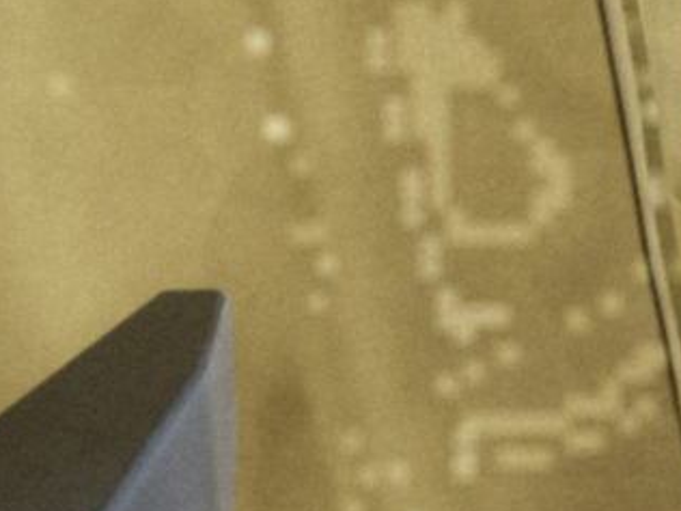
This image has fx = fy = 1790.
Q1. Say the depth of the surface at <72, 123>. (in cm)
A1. Approx. 14.3 cm

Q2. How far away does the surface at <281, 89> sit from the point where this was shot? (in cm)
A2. Approx. 12.5 cm

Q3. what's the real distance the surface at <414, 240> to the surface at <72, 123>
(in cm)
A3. Approx. 3.8 cm

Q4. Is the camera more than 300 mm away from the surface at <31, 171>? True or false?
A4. False

